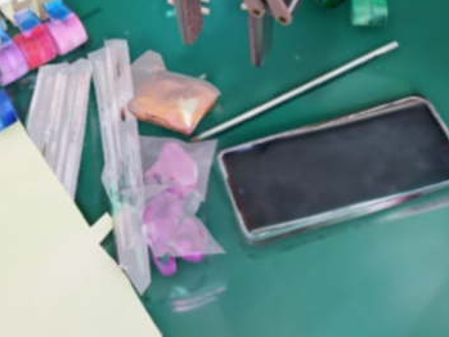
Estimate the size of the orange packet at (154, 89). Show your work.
Real span ~ 7.3 cm
Endpoints: (123, 72), (201, 117)
Span in the image = sqrt((201 - 123)**2 + (117 - 72)**2) = 90 px
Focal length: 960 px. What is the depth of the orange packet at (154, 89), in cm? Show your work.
Distance from the camera = focal length * real span / span in the image = 960 * 7.3 / 90 = 77.9 cm
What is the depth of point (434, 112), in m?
0.703
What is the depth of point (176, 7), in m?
0.674
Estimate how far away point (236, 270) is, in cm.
66.0
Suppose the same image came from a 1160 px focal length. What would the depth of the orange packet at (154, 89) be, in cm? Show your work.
Distance from the camera = focal length * real span / span in the image = 1160 * 7.3 / 90 = 94.1 cm
